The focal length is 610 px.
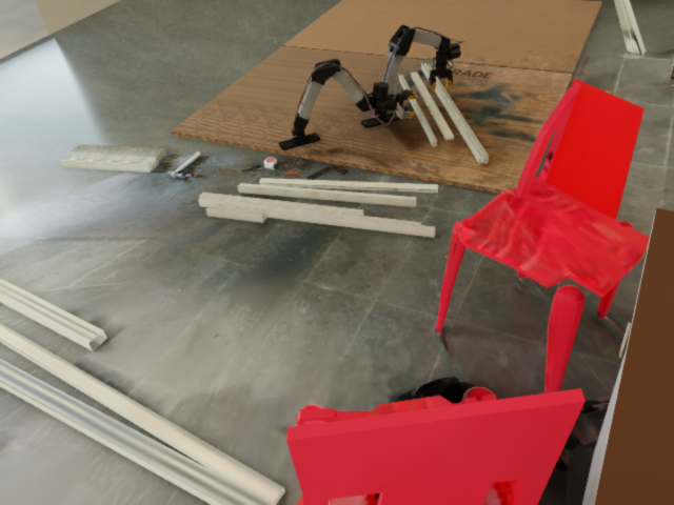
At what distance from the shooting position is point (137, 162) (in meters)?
2.98

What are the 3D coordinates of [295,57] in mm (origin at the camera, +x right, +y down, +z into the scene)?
(-265, -1243, 3881)

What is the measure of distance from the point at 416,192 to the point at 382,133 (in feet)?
1.71

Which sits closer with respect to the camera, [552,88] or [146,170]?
[146,170]

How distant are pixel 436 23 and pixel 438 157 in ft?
5.69

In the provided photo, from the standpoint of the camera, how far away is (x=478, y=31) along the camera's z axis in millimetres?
3939

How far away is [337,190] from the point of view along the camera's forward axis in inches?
103.32

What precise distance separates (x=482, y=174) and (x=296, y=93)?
1316mm

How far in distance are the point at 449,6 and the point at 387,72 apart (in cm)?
172.5

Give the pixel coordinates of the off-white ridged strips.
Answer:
(142,166)

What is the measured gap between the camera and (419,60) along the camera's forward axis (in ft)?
12.01

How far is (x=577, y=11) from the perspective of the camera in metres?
4.05

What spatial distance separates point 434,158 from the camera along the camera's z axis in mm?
2789

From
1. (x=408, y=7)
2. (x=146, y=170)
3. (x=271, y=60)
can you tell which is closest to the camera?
(x=146, y=170)

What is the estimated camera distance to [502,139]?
9.392 feet

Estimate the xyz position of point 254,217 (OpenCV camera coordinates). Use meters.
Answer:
(-0.347, -0.148, 2.557)

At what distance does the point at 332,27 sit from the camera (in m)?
4.23

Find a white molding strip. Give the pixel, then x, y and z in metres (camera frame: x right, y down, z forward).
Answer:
(459,126), at (0.591, -0.607, 2.939)

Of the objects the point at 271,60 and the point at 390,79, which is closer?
the point at 390,79
